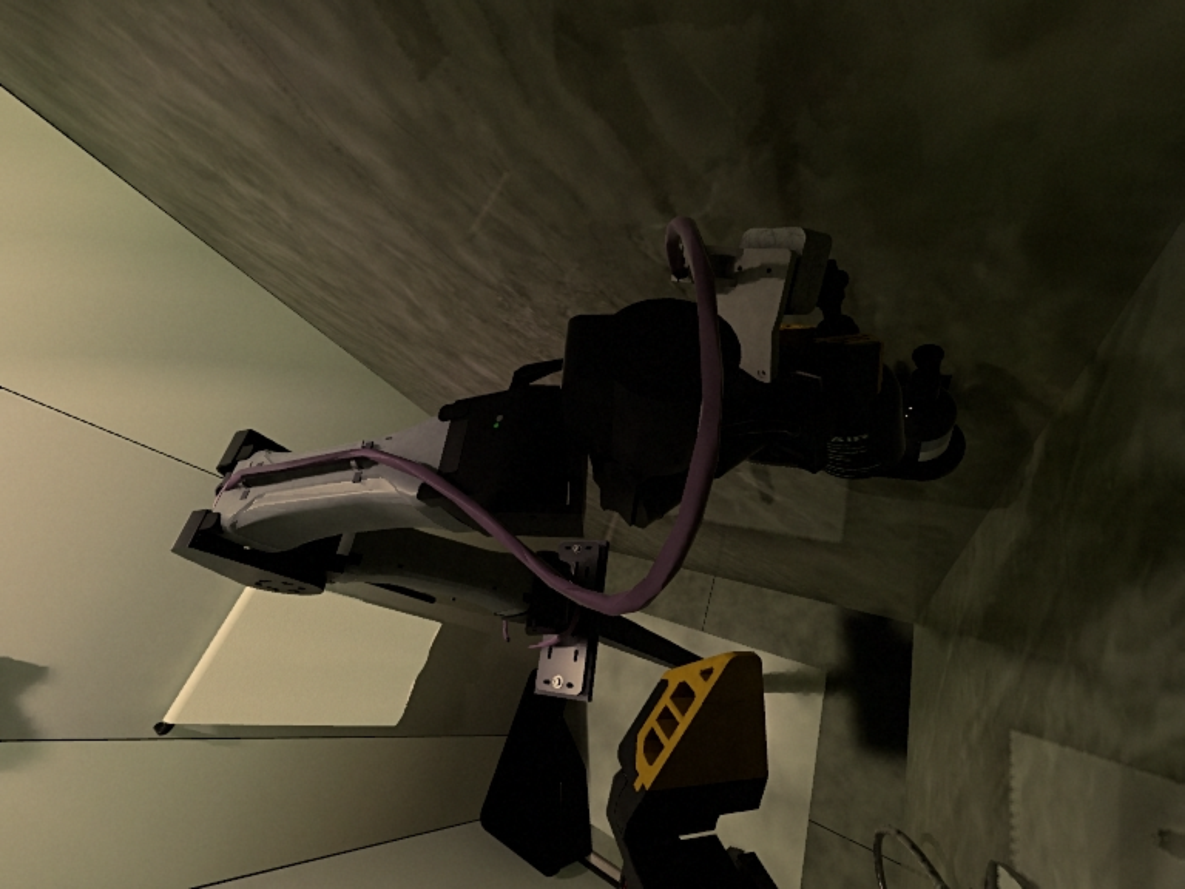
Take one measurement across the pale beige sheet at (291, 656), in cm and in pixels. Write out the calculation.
True size ~ 50.3 cm
Edge pixels: (203, 655), (427, 659)
Size in pixels = sqrt((427 - 203)**2 + (659 - 655)**2) = 224 px
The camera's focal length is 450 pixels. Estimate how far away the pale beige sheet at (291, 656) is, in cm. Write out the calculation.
Distance = focal length * true size / size in pixels = 450 * 50.3 / 224 = 101.0 cm
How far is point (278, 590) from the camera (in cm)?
37.2
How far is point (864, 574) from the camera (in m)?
1.179
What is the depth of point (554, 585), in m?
0.175
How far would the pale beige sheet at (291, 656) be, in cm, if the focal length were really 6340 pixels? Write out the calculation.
Distance = focal length * true size / size in pixels = 6340 * 50.3 / 224 = 1423.7 cm
